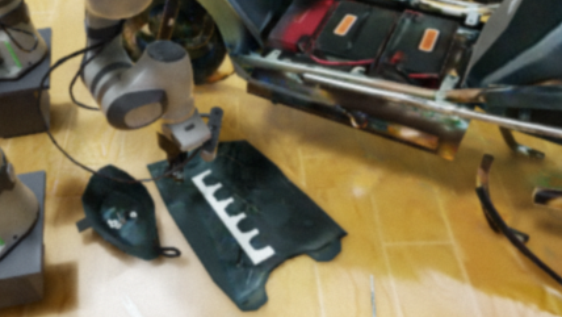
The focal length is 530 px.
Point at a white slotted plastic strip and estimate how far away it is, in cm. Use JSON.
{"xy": [259, 254], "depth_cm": 111.2}
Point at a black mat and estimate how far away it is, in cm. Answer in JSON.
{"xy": [248, 184], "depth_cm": 123.8}
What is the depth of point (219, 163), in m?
1.284
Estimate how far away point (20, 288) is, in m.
1.026
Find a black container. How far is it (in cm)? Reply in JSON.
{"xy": [138, 200], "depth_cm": 123.2}
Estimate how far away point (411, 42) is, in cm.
104.0
